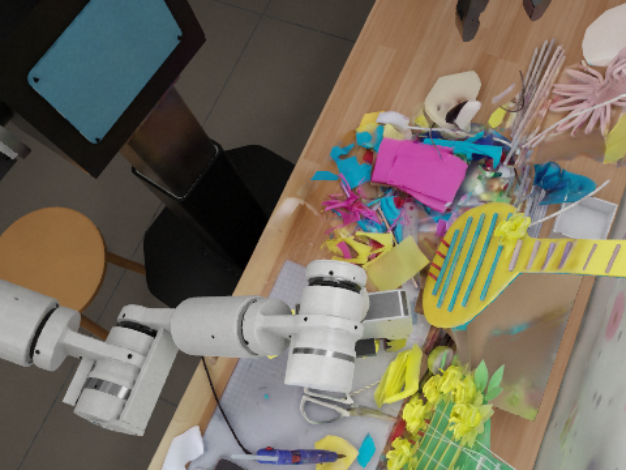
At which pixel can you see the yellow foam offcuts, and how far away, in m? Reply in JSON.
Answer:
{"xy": [360, 259], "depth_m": 1.183}

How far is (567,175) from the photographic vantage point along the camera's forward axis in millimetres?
1137

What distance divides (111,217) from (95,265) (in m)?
0.582

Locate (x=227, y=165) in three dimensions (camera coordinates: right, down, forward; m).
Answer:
(-0.174, -0.142, 1.310)

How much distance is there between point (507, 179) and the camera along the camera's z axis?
1.191 meters

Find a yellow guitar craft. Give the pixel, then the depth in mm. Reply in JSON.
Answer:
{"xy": [451, 281], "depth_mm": 1072}

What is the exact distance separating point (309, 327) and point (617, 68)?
0.787m

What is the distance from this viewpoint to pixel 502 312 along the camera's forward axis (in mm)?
1032

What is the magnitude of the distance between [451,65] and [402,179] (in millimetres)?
282

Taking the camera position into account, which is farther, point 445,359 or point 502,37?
point 502,37

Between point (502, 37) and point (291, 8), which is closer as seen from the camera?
point (502, 37)

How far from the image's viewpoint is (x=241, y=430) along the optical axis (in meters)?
1.123

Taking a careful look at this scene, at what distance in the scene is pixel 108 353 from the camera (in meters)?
0.819

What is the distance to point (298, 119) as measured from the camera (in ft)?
7.068

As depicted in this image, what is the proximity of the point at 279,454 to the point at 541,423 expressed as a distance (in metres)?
0.433

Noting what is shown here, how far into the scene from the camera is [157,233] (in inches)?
71.30

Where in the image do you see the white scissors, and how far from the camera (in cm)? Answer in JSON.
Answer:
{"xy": [382, 415], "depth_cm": 109.0}

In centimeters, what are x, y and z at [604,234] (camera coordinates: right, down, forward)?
(50.5, -0.1, 110.3)

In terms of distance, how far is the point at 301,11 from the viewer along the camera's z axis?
2.295 m

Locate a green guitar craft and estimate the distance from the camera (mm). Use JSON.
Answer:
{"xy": [449, 438], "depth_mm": 954}

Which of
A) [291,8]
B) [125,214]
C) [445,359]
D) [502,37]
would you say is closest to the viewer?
[445,359]
